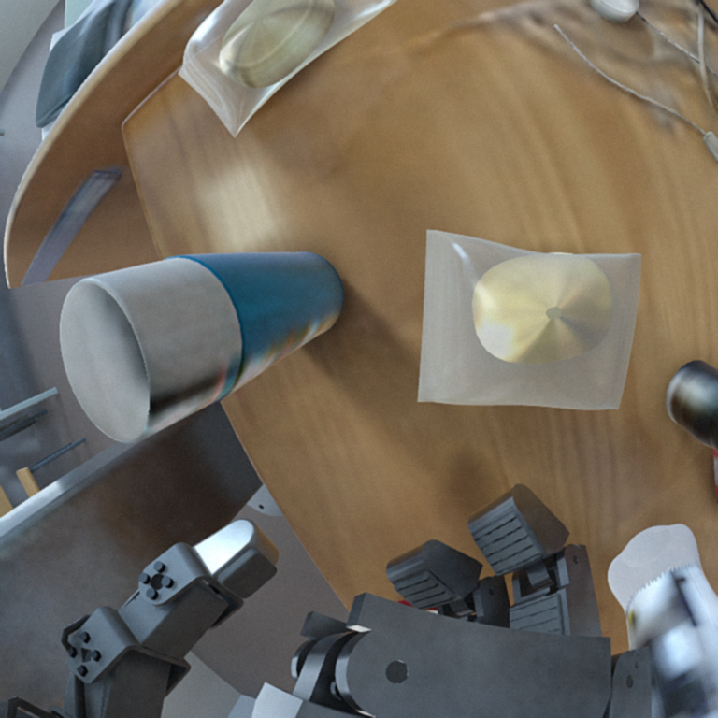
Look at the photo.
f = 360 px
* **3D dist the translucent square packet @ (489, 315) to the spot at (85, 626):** 0.181 meters.
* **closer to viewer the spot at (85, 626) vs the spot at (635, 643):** The spot at (85, 626).
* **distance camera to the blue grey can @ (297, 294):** 0.128 meters.
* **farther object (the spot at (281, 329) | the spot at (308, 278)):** The spot at (308, 278).
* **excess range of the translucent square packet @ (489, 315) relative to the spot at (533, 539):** 0.032 meters.
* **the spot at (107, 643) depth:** 0.065 meters.
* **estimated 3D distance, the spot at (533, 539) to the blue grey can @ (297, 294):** 0.116 meters.
